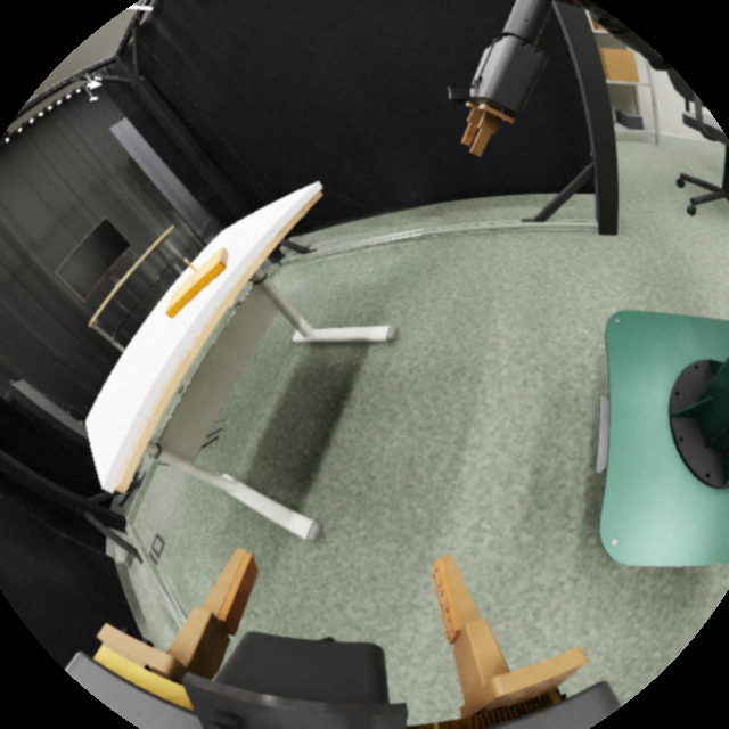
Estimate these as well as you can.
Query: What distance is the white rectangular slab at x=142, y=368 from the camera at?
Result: 46.0 cm
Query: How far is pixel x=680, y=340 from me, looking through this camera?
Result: 34.8 cm
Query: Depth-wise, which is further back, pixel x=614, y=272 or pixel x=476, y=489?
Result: pixel x=614, y=272
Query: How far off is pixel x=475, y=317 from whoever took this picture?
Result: 94.6 cm
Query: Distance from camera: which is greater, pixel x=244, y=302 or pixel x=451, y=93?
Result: pixel x=244, y=302
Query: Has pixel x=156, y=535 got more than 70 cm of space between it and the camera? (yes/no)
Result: yes
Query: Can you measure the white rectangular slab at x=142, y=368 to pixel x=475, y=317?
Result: 95.6 cm
